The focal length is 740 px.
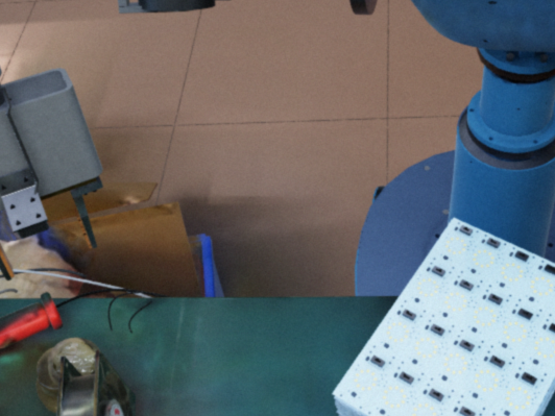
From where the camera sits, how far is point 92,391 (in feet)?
2.317

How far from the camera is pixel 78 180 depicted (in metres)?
0.617

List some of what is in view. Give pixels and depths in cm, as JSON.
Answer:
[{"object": "white populated circuit board", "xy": [481, 377], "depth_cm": 68.8}]

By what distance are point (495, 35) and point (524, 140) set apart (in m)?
0.301

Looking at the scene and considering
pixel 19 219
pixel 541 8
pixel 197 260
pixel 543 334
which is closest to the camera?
pixel 19 219

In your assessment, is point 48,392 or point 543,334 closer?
point 543,334

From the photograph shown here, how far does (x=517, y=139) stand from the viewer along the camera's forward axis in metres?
1.030

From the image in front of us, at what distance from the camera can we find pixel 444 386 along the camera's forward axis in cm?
68.8

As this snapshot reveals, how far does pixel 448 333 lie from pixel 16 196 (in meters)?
0.418

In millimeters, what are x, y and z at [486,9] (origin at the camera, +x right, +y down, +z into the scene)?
(194, -183, 678)

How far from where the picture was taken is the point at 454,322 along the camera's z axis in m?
0.725

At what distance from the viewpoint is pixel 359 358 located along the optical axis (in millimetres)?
719

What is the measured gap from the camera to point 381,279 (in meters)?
1.400

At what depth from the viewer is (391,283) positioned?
139.2 centimetres

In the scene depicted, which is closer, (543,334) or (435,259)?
(543,334)

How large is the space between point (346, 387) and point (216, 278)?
0.872 meters

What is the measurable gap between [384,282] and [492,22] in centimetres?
75.3

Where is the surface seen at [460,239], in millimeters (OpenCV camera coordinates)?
(196, 34, 781)
